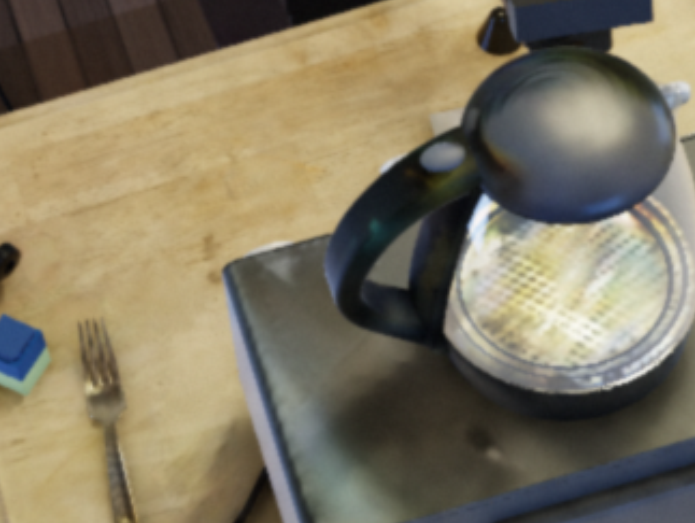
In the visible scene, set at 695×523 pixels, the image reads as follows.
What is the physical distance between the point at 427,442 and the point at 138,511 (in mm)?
293

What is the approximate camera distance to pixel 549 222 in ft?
4.080

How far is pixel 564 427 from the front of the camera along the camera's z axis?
138.7cm

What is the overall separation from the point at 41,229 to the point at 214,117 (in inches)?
6.03

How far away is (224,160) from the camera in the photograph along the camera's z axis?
5.776ft

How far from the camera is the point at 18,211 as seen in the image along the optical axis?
5.733ft

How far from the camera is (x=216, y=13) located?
2.829 meters

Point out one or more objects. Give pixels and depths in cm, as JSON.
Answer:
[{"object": "glass electric kettle", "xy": [504, 196], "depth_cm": 124.7}]

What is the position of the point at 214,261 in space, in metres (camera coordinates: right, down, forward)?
(-0.094, 0.000, 1.713)

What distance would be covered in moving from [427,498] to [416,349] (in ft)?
0.321

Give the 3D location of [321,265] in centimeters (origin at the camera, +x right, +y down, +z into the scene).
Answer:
(-1.6, 0.3, 145.8)

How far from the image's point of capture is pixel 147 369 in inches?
65.67

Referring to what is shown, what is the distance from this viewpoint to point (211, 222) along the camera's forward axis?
173.1cm

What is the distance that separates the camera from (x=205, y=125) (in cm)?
177.9
